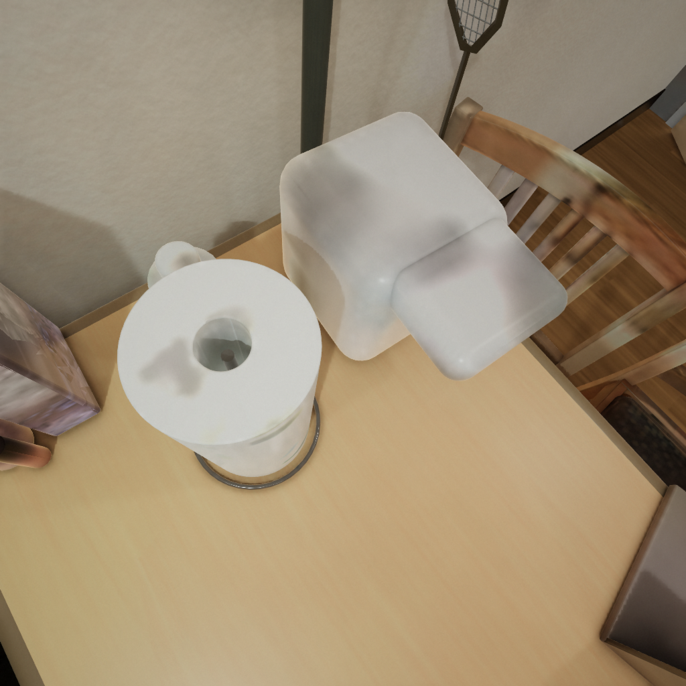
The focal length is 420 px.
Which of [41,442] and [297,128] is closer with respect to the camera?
[41,442]

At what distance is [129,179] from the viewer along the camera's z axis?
491 millimetres

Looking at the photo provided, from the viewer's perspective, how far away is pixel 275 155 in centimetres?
61.8

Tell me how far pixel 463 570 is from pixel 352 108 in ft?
2.176

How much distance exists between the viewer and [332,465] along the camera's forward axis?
552mm

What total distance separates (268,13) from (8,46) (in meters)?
0.243

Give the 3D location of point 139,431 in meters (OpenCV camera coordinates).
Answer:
(-0.260, 0.112, 0.542)

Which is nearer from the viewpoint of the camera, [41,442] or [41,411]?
[41,411]

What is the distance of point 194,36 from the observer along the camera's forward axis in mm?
412

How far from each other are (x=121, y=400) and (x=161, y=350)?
0.318 m

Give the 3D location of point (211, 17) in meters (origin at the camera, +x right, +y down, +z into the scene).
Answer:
(-0.127, -0.313, 0.408)

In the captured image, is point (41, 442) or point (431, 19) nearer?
point (41, 442)

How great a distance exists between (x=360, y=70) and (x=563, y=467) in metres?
0.619

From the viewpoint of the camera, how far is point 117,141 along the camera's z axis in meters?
0.445

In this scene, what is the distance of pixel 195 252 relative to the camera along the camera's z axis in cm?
43.1

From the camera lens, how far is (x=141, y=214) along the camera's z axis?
1.779ft

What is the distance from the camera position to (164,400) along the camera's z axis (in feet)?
0.913
